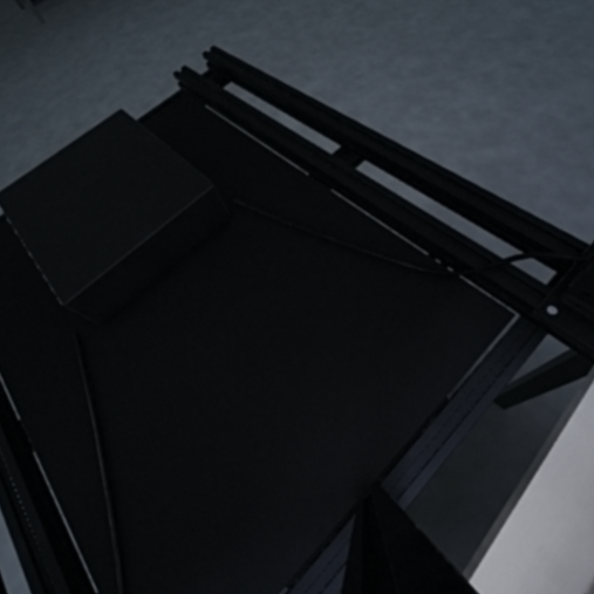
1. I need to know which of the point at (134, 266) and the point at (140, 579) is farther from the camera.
The farther one is the point at (134, 266).
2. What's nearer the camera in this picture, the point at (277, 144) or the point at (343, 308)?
Should be the point at (343, 308).
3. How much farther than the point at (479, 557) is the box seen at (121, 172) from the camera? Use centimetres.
The box seen at (121, 172) sits 16.8 centimeters further back.
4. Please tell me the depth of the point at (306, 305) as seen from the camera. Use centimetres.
Around 44.3 centimeters.
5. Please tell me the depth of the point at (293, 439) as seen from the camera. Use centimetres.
38.3 centimeters or so.
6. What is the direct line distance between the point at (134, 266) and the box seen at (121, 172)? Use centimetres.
Straight line: 14.9 centimeters.
